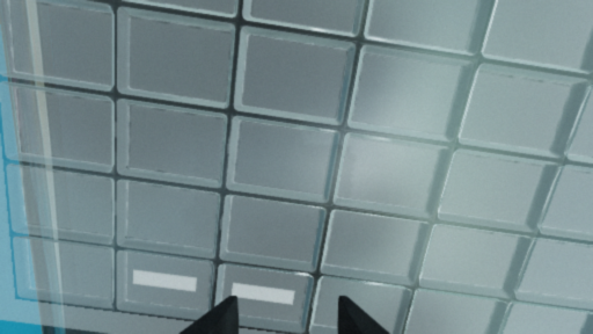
What is the depth value of the thin white strip at (x=176, y=280)? Tell me briefly.
Answer:
The depth is 12.2 cm.
Quick sanity check: the spot at pixel (x=209, y=326) more than 4 cm out from the camera? Yes or no?
Answer:
Yes.
Pick the nearer of the spot at pixel (x=26, y=328) and the spot at pixel (x=343, y=311). Tell me briefly.
Answer:
That would be the spot at pixel (x=343, y=311).
How far is the spot at pixel (x=233, y=328) located from the thin white strip at (x=176, y=280)? Tell me briefly.
Answer:
Around 3.9 cm, point to point.
